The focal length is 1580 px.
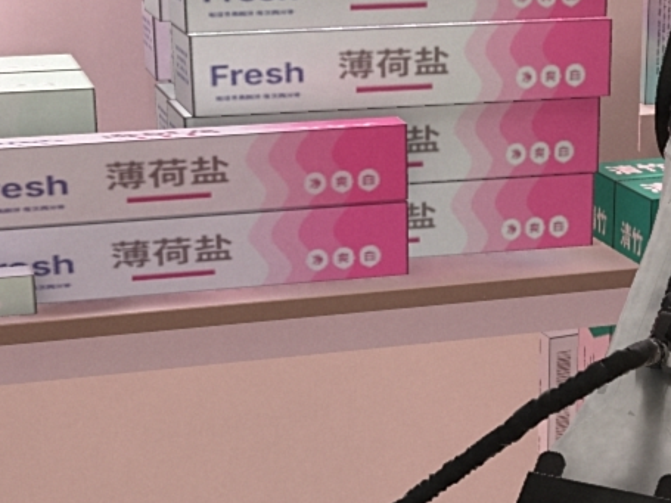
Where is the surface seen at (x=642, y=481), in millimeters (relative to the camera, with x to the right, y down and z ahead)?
(119, 90, 608)

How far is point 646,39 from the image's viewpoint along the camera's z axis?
125.8 centimetres

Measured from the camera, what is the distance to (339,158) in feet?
2.65

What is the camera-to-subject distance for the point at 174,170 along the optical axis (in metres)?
0.79

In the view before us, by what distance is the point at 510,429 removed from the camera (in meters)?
0.61

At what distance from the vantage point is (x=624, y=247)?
0.89 meters

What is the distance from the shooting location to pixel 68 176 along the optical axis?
0.78 metres

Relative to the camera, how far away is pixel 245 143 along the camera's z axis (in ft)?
2.61

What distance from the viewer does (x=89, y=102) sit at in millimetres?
819

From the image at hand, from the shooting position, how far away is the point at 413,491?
2.087 ft
